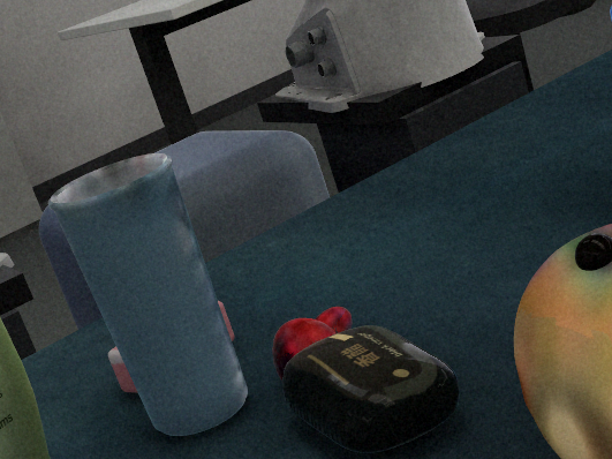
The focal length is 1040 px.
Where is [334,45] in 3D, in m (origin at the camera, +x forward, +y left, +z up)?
(0.921, -0.025, 0.163)

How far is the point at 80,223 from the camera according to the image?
1.380 feet

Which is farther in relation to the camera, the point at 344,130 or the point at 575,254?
the point at 344,130

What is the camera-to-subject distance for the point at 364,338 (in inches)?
16.76

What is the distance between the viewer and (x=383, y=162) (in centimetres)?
93.4

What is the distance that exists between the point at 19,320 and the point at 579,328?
49.6 centimetres

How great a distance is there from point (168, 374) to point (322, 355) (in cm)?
7.0

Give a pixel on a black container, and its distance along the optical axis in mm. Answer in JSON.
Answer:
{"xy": [368, 386], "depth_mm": 388}

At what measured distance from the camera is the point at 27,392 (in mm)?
352

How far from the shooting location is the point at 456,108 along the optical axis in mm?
908

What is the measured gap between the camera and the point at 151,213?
16.69 inches

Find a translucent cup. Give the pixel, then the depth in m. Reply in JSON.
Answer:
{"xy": [186, 394], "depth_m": 0.447}

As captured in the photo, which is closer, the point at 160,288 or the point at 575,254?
the point at 575,254

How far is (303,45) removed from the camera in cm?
96.5

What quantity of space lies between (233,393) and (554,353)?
7.36 inches

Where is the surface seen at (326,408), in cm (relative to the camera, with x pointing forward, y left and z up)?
(39.6, -0.8, -6.8)

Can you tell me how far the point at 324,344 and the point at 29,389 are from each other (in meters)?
0.13

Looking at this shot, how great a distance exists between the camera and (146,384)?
449mm
